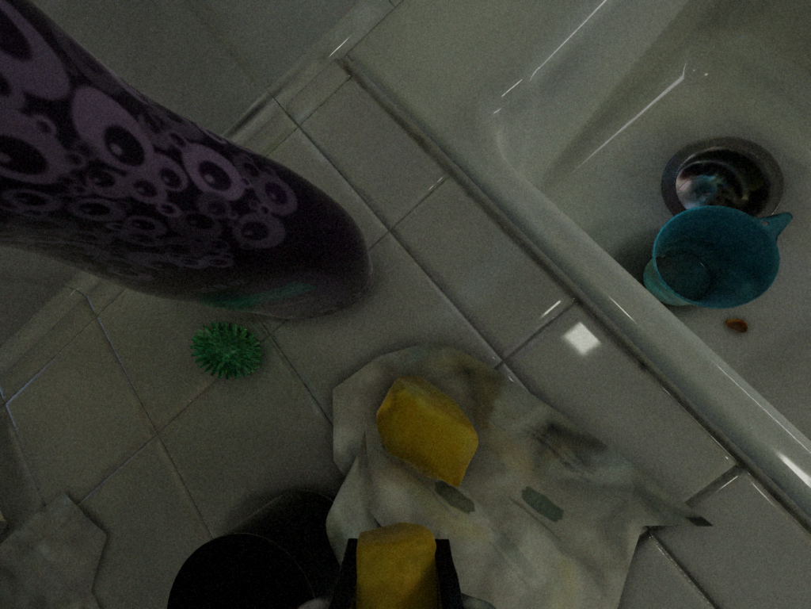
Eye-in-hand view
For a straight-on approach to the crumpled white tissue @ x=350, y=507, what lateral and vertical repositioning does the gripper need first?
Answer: Left 3 centimeters and up 0 centimeters
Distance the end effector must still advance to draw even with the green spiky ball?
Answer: Roughly 7 centimeters
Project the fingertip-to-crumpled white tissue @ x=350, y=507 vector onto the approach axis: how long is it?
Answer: Roughly 4 centimeters
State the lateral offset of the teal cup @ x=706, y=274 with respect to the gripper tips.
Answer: Right 32 centimeters
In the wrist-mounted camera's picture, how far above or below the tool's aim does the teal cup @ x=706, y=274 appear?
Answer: Up 14 centimeters
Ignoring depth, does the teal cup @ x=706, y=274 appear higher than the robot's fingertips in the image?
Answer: Yes
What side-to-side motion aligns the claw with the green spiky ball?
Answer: Left 10 centimeters
